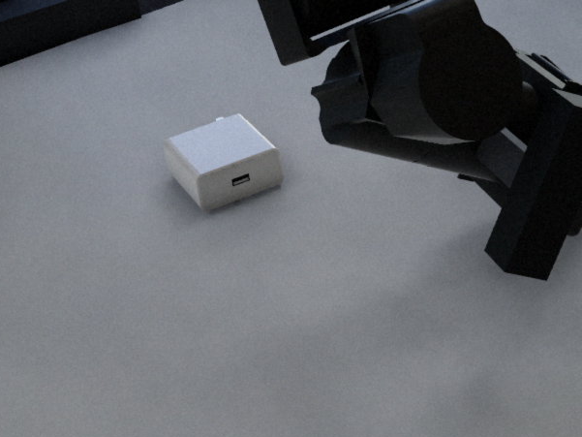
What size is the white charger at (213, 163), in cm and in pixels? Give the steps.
Real span: about 6.9 cm
Endpoints: (175, 178), (270, 142)
Span in pixels = sqrt((270 - 175)^2 + (178 - 142)^2) = 102 px
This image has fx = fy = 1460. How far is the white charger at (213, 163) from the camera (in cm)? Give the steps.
Depth = focal length * real span / span in pixels = 1460 * 6.9 / 102 = 98.8 cm
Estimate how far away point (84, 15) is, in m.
1.199
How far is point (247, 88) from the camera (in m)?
1.077
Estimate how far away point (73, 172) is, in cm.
101.5
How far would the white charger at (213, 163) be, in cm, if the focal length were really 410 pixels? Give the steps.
Depth = focal length * real span / span in pixels = 410 * 6.9 / 102 = 27.7 cm
